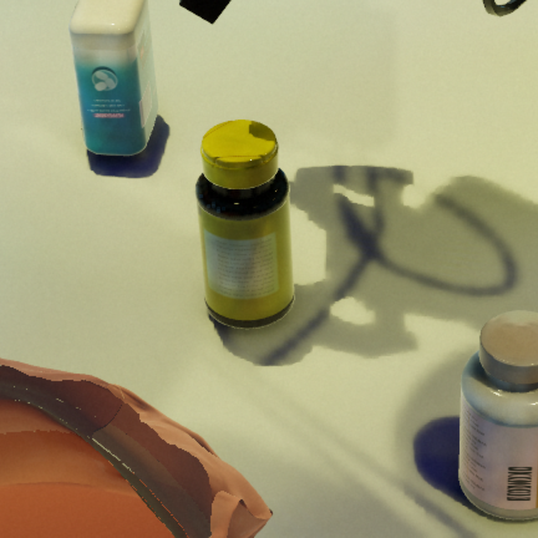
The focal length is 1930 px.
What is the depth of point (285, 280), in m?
1.042
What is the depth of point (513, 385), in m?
0.894
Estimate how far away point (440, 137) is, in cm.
118.9
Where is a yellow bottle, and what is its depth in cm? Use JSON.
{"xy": [253, 249], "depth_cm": 101.4}
